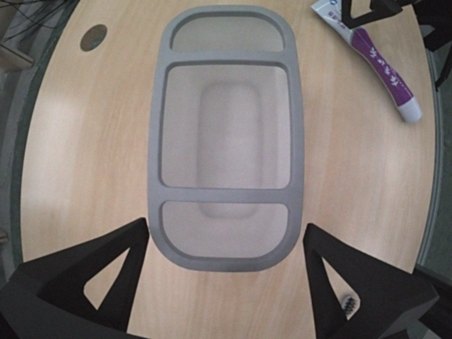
Measured along the approach axis, the fingertips are short of the toothbrush holder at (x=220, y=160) by eleven centimetres.
In the pointing direction, the distance still to close between the jaws and the spot at (x=166, y=172) is three centimetres.
To grasp the toothbrush holder, the jaws have to slide left.
The remaining forward travel before the fingers are even with the spot at (x=397, y=252) is six centimetres.
Laterally, the spot at (x=271, y=181) lies away from the gripper tips by three centimetres to the right.
